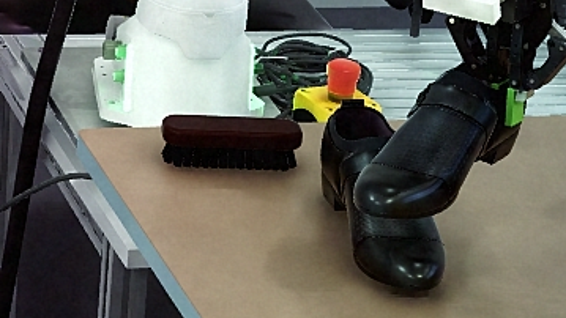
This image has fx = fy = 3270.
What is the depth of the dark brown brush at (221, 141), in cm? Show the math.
Real size ≈ 13.6 cm
Edges: (164, 139), (300, 145)
Size in pixels = √((300 - 164)² + (145 - 139)²) = 136 px
Depth = focal length × real size / size in pixels = 3270 × 13.6 / 136 = 327.0 cm
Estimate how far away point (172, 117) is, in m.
3.257
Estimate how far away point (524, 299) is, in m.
3.063
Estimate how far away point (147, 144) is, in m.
3.291
